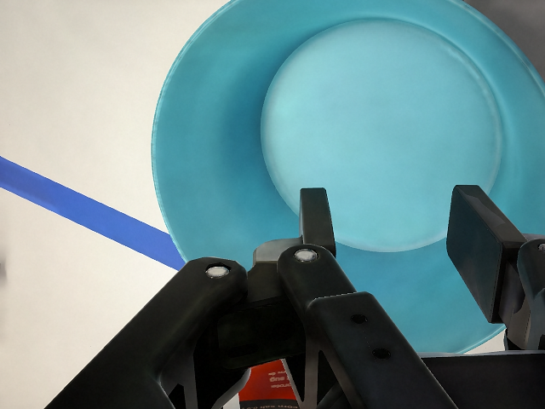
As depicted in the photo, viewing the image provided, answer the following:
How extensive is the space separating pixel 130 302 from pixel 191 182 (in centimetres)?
15.4

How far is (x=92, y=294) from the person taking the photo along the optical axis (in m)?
0.419

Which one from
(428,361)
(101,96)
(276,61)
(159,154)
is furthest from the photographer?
(101,96)

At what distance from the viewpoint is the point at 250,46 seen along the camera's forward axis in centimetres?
26.5

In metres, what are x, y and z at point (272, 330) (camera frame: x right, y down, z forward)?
(0.000, 0.026, 0.122)

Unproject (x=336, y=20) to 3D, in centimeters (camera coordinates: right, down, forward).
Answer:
(3.0, -8.5, 27.4)

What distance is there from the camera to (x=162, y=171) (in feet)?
0.909

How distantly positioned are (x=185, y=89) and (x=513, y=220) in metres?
0.154

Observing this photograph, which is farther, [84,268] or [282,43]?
[84,268]

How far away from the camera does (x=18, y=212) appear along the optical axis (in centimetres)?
41.3

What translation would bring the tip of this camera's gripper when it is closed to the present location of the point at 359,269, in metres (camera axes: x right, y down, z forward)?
(0.014, 0.031, 0.144)

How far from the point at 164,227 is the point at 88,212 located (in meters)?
0.057

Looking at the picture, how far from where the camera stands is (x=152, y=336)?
99 millimetres

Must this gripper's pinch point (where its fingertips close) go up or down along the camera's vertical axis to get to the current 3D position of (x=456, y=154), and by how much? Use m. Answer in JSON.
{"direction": "up", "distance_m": 0.028}

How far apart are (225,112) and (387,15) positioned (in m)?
0.088

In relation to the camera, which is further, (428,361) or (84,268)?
(84,268)

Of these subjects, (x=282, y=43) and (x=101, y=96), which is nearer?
(x=282, y=43)

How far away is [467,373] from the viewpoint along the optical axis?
9.4cm

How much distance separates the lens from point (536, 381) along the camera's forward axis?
0.092 meters

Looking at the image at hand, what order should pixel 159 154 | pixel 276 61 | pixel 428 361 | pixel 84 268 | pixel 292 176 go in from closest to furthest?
pixel 428 361, pixel 159 154, pixel 276 61, pixel 292 176, pixel 84 268

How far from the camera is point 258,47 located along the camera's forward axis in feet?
0.880

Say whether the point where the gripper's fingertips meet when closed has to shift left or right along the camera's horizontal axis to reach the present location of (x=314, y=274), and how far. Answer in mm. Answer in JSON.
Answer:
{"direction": "left", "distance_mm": 24}

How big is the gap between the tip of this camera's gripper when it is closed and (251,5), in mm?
111

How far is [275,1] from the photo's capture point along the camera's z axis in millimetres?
236

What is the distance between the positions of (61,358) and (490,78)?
14.70 inches

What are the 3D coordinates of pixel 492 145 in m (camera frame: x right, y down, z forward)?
(0.105, -0.028, 0.282)

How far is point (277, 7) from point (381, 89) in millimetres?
75
